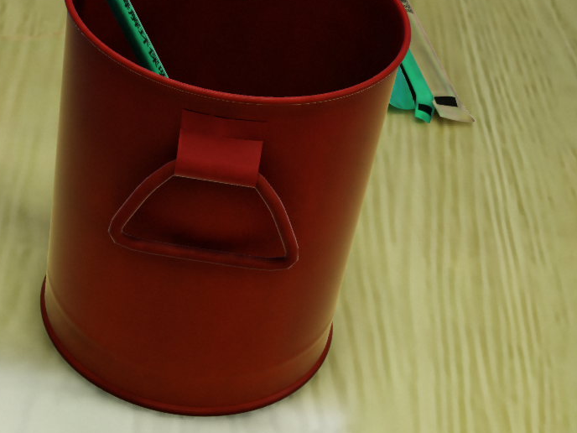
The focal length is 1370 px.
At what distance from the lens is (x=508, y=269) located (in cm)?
49.5

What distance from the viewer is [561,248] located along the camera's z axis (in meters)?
0.510

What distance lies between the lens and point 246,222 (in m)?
0.368

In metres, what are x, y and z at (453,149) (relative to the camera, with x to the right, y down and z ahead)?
(0.065, -0.026, 0.549)

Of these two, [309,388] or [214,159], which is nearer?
[214,159]

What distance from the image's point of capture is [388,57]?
1.307ft

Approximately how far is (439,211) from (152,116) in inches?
7.49

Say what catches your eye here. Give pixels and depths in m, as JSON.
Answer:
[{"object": "green straw", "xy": [418, 85], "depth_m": 0.572}]

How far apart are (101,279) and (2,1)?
0.229 metres

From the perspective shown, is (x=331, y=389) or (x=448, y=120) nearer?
(x=331, y=389)

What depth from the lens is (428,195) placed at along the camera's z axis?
0.523 m

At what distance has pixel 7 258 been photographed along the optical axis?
0.454 m

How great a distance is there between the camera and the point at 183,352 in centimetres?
39.6

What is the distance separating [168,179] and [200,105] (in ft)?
0.085

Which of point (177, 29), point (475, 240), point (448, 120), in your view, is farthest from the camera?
point (448, 120)

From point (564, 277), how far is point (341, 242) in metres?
0.129

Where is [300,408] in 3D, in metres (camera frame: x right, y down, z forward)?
(0.004, 0.059, 0.423)

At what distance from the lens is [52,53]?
1.823 ft
